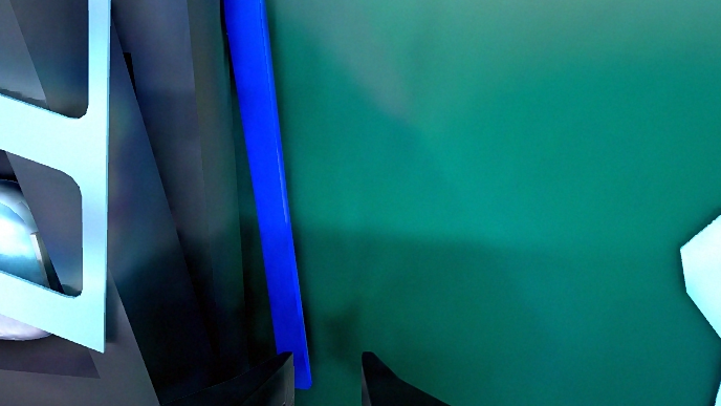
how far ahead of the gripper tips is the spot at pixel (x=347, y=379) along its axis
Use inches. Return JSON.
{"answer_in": 0.8}
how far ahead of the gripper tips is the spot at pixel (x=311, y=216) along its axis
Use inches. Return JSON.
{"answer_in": 0.4}
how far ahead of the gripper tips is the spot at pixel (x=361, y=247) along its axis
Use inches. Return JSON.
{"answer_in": 0.4}
